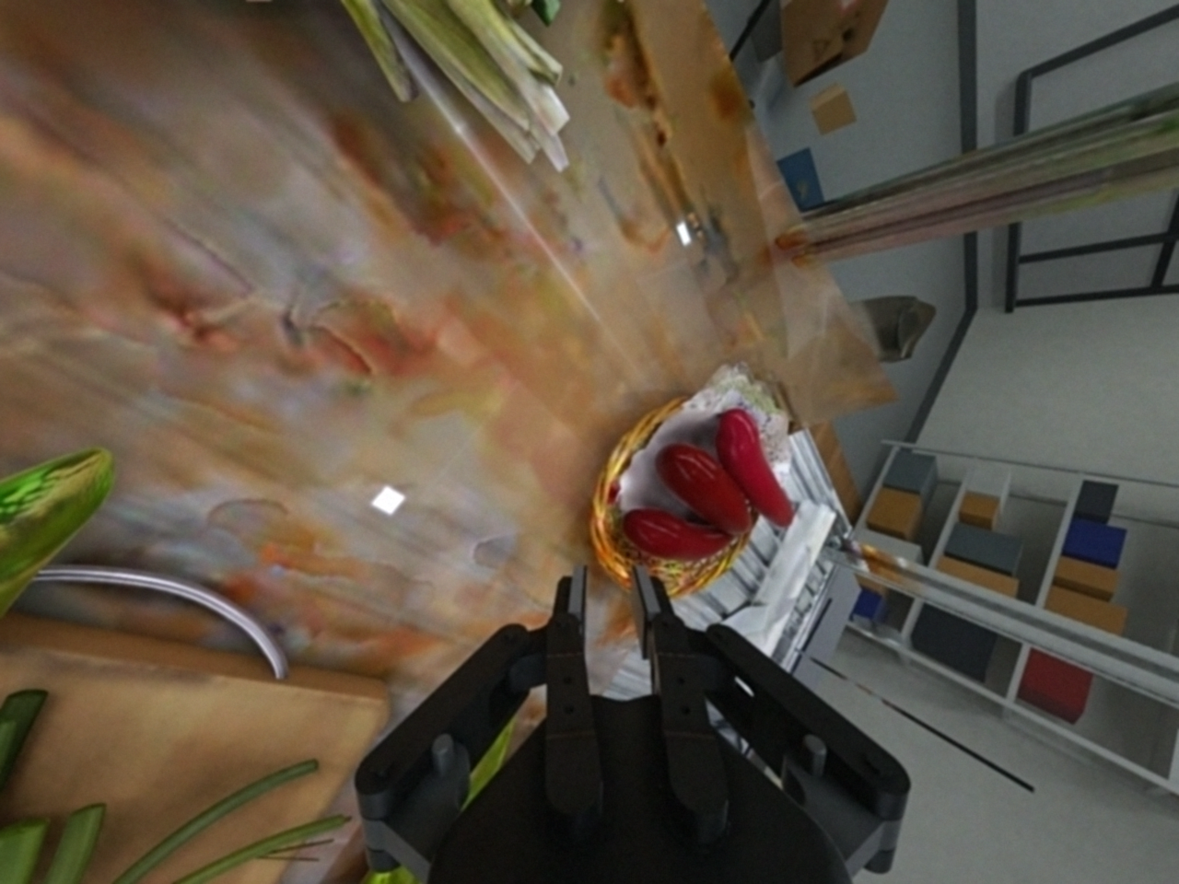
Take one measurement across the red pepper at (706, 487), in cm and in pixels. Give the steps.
Physical size ≈ 4.0 cm
Edges: (688, 506), (723, 470)
Size in pixels = sqrt((723 - 688)^2 + (506 - 470)^2) = 50 px
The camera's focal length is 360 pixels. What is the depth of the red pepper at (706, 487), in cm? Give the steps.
Depth = focal length * physical size / size in pixels = 360 * 4.0 / 50 = 28.8 cm
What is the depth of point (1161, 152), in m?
0.144
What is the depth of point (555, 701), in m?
0.096
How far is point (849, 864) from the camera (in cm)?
7.5
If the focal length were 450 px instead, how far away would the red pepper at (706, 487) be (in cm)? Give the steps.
Depth = focal length * physical size / size in pixels = 450 * 4.0 / 50 = 36.0 cm
